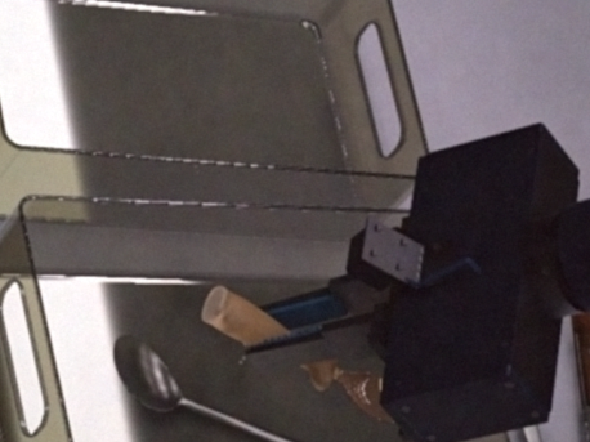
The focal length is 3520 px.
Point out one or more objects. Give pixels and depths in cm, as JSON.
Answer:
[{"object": "tan utensil", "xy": [231, 306], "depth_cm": 181.7}, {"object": "silver metal spoon", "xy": [133, 362], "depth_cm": 184.3}]

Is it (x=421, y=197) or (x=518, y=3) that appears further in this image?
(x=518, y=3)

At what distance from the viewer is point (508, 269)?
1738mm

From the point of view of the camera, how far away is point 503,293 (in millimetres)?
1730

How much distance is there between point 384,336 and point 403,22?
35.9cm

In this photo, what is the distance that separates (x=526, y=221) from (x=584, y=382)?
10.03 inches

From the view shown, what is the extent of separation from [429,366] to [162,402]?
18.1cm

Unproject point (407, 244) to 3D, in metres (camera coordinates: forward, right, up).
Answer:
(1.773, 0.057, -0.012)

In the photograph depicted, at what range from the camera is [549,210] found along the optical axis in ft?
5.82

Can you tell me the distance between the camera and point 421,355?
1.73 meters

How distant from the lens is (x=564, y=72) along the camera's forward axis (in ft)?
6.94

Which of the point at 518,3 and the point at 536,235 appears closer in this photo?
the point at 536,235

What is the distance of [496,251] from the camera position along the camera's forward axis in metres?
1.75

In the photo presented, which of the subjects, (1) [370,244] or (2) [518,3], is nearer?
(1) [370,244]

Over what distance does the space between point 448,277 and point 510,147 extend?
0.268ft

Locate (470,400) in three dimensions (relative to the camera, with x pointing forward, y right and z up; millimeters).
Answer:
(1715, 86, -87)

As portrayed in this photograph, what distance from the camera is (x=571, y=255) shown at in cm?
171.8

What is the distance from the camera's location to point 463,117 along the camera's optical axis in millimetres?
2058
